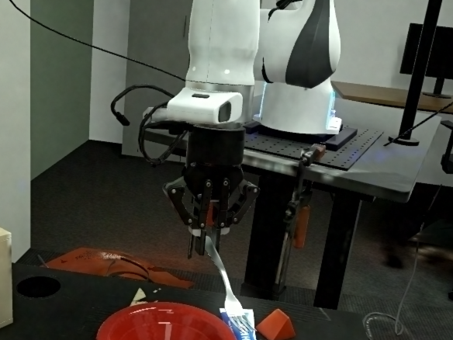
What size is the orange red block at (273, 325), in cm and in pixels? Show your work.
Actual size ≈ 4.3 cm
Endpoints: (266, 316), (286, 339)
Apparent size = √((286 − 266)² + (339 − 316)²) = 30 px
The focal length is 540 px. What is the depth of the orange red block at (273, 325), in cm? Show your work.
Distance = focal length × actual size / apparent size = 540 × 4.3 / 30 = 77.4 cm
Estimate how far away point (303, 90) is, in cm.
107.2
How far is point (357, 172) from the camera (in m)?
0.981
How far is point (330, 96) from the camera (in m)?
1.089
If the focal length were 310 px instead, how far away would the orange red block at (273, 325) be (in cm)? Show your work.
Distance = focal length × actual size / apparent size = 310 × 4.3 / 30 = 44.4 cm
